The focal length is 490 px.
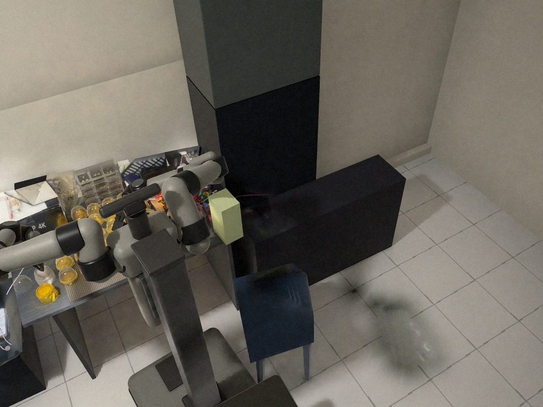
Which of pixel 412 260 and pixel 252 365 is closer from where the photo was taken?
pixel 252 365

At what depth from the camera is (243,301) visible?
85.53 inches

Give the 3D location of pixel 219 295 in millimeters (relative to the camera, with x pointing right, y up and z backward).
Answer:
(-285, -508, -2693)

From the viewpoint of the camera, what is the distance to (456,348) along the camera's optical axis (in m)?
2.42

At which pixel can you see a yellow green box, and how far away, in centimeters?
(225, 208), 191.2 centimeters

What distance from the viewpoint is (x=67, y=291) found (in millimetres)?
1902

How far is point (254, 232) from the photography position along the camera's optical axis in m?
2.29

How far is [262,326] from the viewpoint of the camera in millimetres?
2078

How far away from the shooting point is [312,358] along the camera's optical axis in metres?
2.41

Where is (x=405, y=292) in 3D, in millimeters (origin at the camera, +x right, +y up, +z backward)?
(732, -485, -2665)

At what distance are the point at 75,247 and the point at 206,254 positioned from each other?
153.3 centimetres

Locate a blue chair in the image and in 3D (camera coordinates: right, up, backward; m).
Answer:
(285, 326), at (0.060, -0.523, -2.076)

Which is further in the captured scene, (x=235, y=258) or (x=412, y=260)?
(x=412, y=260)

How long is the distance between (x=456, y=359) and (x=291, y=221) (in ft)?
3.46

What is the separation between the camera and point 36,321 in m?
1.82

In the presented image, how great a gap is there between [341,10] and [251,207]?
107.6 cm

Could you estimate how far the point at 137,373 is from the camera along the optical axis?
2.19 metres

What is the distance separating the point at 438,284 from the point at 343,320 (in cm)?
59.1

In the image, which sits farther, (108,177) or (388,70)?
(388,70)
